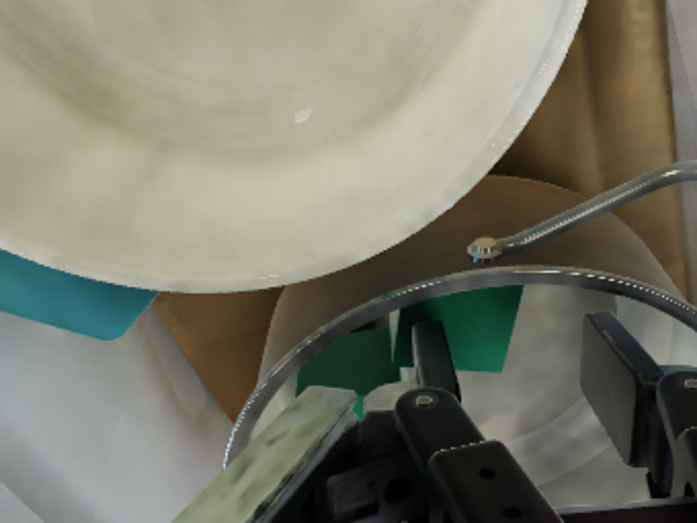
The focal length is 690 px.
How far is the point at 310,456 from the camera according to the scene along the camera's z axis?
107 mm

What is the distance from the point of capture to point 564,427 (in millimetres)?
227

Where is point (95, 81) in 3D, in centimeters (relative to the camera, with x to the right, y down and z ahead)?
(-5.5, -3.9, 16.4)

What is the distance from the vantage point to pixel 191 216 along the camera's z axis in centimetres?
14.5

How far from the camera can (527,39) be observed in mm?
114

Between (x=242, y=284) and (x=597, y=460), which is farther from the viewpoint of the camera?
(x=597, y=460)

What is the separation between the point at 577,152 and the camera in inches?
7.06

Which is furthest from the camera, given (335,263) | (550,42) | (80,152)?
(80,152)

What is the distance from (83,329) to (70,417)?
0.098 feet

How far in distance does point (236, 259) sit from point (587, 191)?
10.3 cm

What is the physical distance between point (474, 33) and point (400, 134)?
2.5 centimetres

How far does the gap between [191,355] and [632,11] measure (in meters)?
0.154

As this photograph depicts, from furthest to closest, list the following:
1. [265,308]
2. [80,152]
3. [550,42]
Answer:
[265,308] → [80,152] → [550,42]

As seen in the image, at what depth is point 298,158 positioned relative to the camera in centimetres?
16.3

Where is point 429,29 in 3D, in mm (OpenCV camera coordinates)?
(18, -50, 156)

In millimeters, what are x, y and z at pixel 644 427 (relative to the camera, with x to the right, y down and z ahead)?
(60, 34, 132)

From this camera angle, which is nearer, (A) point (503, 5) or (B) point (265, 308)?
(A) point (503, 5)

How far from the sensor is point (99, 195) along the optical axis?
14.2cm

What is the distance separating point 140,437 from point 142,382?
1.9 centimetres

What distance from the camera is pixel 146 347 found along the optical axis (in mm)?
210

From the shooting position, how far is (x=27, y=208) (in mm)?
131

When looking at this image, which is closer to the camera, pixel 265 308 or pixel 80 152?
pixel 80 152
